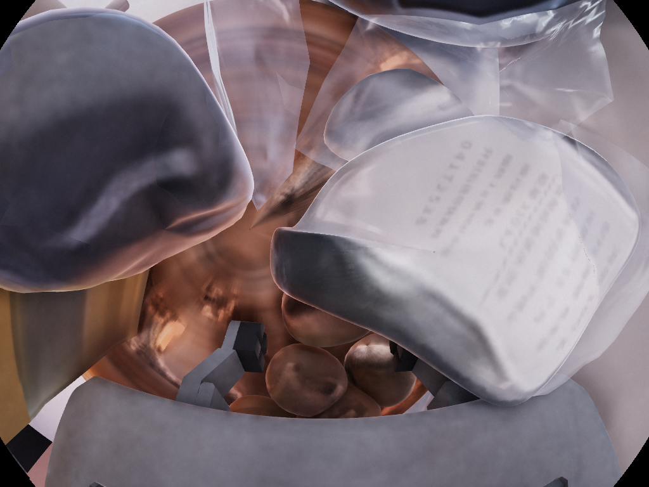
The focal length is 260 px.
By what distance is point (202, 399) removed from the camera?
71mm

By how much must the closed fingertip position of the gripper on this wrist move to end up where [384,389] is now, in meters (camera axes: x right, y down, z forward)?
(0.028, 0.035, 0.002)

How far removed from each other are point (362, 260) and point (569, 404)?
0.326 feet

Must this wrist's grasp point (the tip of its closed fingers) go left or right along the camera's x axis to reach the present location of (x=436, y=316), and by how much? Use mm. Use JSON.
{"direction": "right", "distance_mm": 33}

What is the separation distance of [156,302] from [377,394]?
0.436ft

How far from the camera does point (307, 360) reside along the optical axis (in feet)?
0.380

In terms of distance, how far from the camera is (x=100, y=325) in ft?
0.260

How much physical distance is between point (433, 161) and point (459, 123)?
17 mm

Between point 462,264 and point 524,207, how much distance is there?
0.030m

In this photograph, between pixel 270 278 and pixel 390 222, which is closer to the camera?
pixel 390 222

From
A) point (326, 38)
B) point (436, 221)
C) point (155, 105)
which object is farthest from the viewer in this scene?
point (326, 38)

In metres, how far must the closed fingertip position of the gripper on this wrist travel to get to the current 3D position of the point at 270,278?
0.045

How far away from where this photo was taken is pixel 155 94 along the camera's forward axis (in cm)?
3.4

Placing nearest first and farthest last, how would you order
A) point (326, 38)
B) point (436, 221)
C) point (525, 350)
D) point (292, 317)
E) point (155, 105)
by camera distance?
1. point (155, 105)
2. point (525, 350)
3. point (436, 221)
4. point (292, 317)
5. point (326, 38)

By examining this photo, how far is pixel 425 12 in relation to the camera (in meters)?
0.082

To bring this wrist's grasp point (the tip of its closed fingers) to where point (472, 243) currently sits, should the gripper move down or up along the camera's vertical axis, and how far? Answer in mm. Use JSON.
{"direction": "up", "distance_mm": 39}

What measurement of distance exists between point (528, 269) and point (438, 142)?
0.163 ft

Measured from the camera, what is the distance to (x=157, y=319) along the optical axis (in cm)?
12.8

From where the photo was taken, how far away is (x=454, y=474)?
0.044 m

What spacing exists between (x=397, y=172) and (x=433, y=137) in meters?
0.017

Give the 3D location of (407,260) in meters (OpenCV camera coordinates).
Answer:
(0.028, 0.006, 0.085)

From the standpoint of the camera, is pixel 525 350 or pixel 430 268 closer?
pixel 525 350

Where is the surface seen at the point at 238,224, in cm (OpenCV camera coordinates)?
(-4.6, -1.0, 13.4)

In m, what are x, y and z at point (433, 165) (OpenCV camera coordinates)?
(0.035, -0.025, 0.076)

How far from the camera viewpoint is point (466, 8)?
0.070m

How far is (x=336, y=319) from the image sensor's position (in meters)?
0.108

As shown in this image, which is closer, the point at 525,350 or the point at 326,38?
the point at 525,350
